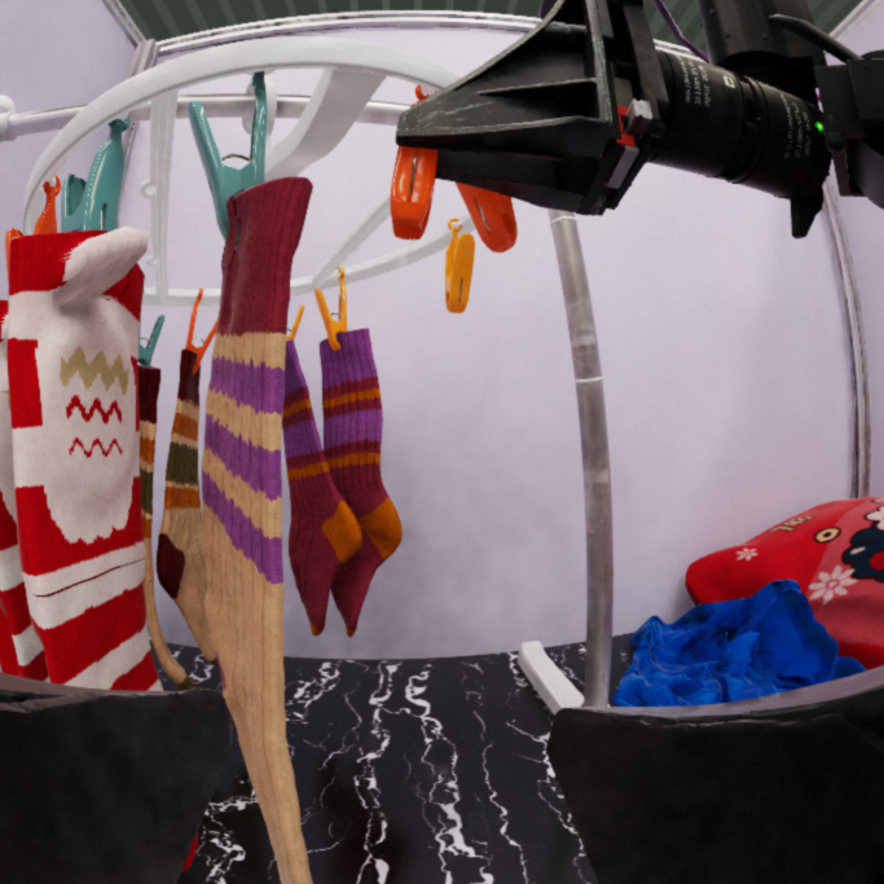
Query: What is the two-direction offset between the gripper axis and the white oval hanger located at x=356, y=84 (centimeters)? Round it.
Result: Shift 2cm left and 16cm up.
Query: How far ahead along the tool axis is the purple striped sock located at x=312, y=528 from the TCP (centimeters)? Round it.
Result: Approximately 34cm.
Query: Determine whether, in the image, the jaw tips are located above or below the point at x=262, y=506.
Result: The jaw tips appear below the point at x=262, y=506 in the image.
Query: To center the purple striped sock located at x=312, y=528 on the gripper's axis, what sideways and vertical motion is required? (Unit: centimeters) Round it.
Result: Move 8cm left and 13cm down.
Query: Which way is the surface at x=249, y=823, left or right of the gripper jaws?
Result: My answer: left.
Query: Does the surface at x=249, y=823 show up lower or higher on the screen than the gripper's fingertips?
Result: In the photo, the surface at x=249, y=823 appears lower than the gripper's fingertips.
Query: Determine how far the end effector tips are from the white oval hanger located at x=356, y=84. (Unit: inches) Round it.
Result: roughly 8in
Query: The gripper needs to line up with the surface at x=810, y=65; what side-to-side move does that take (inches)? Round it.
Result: 8in right, roughly.
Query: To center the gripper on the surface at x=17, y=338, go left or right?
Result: Left!
